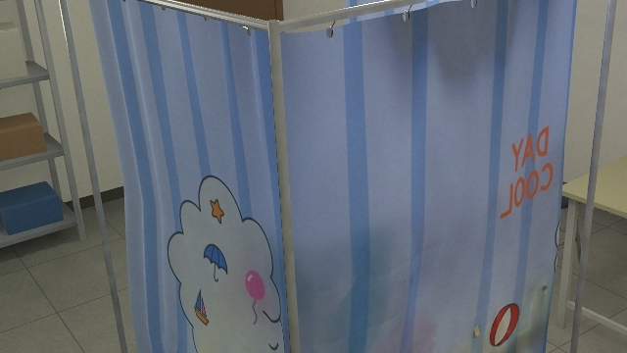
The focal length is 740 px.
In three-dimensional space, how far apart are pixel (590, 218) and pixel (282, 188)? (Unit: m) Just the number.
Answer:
1.2
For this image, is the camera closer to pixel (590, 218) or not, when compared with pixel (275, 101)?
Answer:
nope
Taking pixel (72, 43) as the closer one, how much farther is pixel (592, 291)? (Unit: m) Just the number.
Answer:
1.7
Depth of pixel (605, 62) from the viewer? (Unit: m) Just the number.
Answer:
2.1
